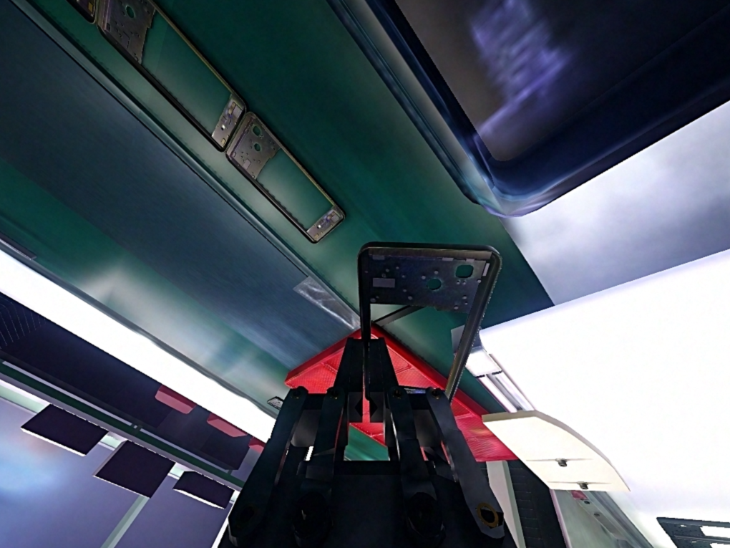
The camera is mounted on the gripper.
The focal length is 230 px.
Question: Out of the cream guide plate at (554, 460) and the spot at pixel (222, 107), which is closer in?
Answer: spot at pixel (222, 107)

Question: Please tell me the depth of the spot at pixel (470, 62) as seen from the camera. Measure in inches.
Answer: 2.6

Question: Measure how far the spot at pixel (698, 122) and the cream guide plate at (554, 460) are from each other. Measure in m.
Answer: 0.428

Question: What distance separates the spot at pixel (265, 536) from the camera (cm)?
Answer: 6.9

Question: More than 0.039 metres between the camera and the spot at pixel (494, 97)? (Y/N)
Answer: Y.

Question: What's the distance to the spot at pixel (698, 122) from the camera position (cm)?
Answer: 19.6

